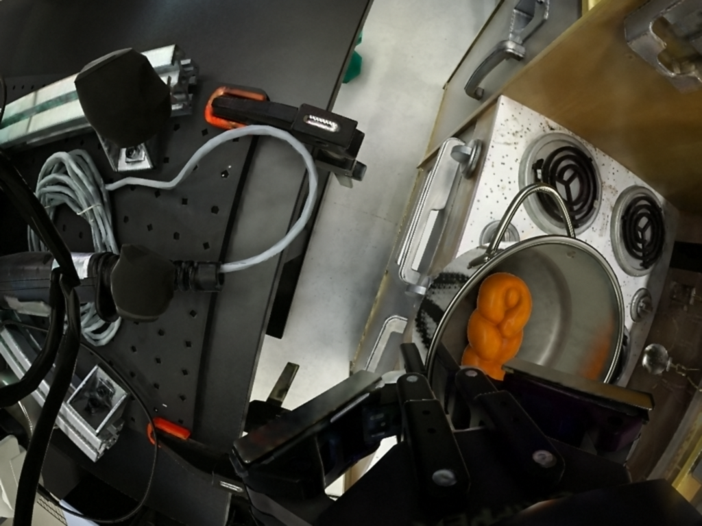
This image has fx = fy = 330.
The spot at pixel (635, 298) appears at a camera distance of 14.2 inches.
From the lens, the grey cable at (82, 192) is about 7.2 inches away.
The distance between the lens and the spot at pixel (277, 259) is 8.8 inches.
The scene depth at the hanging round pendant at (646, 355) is 12.3 inches.
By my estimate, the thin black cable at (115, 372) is 8.3 inches from the camera.
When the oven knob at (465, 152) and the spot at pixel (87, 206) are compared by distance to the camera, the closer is the spot at pixel (87, 206).
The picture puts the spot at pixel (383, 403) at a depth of 4.3 inches.
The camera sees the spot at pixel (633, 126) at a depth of 9.8 inches.
